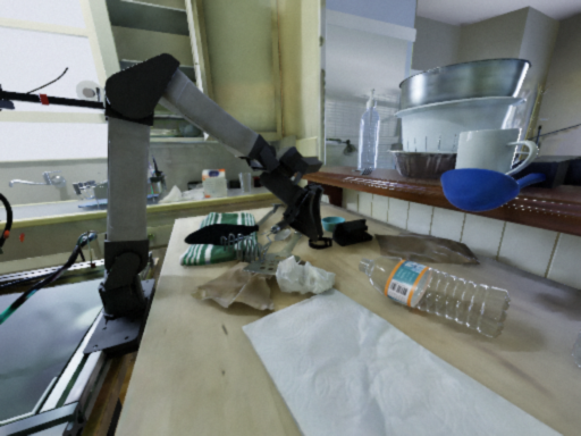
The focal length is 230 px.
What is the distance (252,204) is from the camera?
141.1 centimetres

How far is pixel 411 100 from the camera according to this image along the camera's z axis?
549mm

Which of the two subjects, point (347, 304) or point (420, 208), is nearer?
point (347, 304)

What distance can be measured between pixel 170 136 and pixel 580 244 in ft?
5.538

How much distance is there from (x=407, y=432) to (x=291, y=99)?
152.5cm

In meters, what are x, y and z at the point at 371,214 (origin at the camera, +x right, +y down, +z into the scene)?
(0.317, -0.016, 0.882)

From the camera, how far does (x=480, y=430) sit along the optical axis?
18.9cm

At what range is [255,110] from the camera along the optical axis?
1.484 meters

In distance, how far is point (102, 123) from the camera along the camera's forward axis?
144.1 cm

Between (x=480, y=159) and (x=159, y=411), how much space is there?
562 millimetres

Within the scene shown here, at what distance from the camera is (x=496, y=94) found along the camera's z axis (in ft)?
1.519

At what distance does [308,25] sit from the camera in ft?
3.648

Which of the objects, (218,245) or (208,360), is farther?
(218,245)

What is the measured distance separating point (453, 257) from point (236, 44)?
1.570 m

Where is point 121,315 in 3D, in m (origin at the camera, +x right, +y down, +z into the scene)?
(-0.301, 0.173, 0.404)

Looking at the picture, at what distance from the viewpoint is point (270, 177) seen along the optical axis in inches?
21.46

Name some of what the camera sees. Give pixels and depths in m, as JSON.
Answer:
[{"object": "green striped towel", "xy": [210, 256], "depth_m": 0.499}, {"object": "crumpled brown paper", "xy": [228, 292], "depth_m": 0.383}, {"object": "steel bowl", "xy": [444, 80], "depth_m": 0.479}, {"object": "blue ladle", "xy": [471, 182], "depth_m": 0.284}]

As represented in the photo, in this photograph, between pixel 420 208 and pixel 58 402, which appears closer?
pixel 58 402
